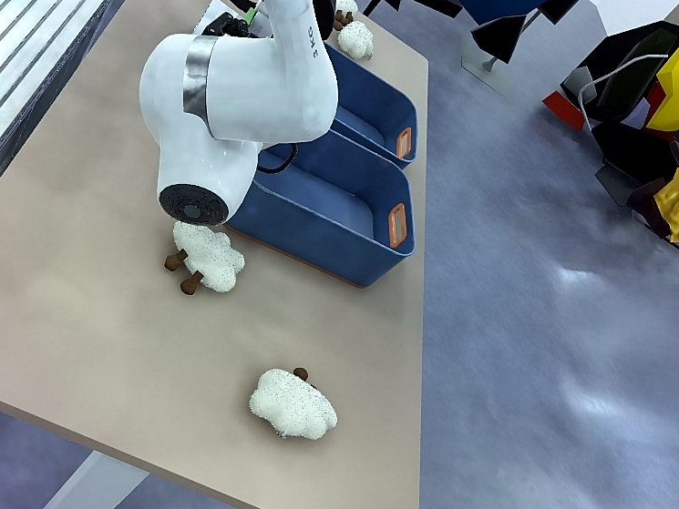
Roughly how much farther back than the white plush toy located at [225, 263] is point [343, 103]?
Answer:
43.5 centimeters
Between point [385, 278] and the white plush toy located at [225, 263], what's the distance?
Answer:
31.2 centimeters
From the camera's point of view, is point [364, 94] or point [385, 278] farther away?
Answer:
Point [364, 94]
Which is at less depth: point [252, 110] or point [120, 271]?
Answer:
Point [252, 110]
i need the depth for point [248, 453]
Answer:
81.5 centimeters
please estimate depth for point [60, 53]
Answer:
124.5 centimeters
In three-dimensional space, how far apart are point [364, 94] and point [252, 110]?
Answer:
68.9 centimeters
